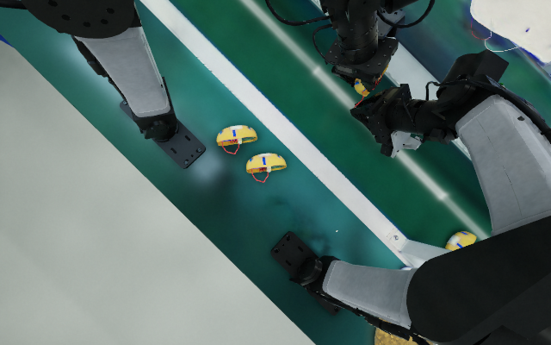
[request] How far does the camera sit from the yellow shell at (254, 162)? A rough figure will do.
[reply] The z-distance from the camera to the yellow shell at (254, 162) is 52 centimetres.
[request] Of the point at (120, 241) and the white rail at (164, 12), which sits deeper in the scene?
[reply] Comparing how far the point at (120, 241) and the white rail at (164, 12) are from the camera, the farther is the point at (120, 241).
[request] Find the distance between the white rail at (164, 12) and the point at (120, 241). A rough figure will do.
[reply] The distance from the white rail at (164, 12) to the point at (120, 241) is 107 centimetres.
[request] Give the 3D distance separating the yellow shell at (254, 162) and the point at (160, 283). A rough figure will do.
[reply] The yellow shell at (254, 162) and the point at (160, 283) sit about 102 centimetres from each other.
